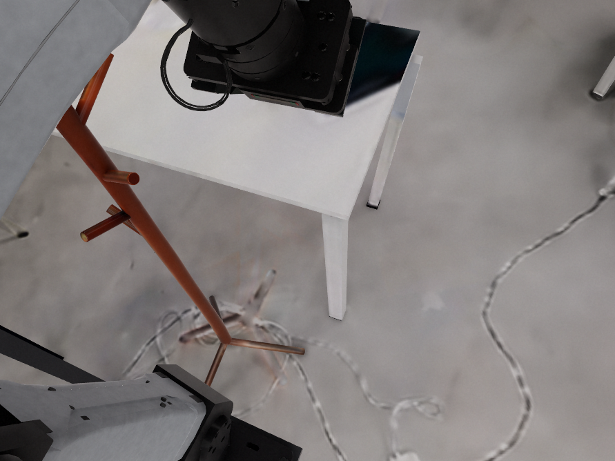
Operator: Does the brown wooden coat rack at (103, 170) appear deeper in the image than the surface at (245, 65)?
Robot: yes
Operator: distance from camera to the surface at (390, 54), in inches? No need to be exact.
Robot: About 47 inches from the camera.
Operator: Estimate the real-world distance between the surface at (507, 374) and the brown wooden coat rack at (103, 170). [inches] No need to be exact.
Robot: 54 inches
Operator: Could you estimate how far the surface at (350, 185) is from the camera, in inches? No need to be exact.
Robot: It's roughly 39 inches from the lens.
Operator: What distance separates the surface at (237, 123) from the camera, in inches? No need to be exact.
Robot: Close to 44 inches.
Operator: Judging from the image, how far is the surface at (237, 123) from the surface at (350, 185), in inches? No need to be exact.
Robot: Just about 13 inches.
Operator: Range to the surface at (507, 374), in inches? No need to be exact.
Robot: The depth is 59 inches.
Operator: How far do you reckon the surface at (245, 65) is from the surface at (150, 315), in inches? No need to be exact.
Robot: approx 61 inches
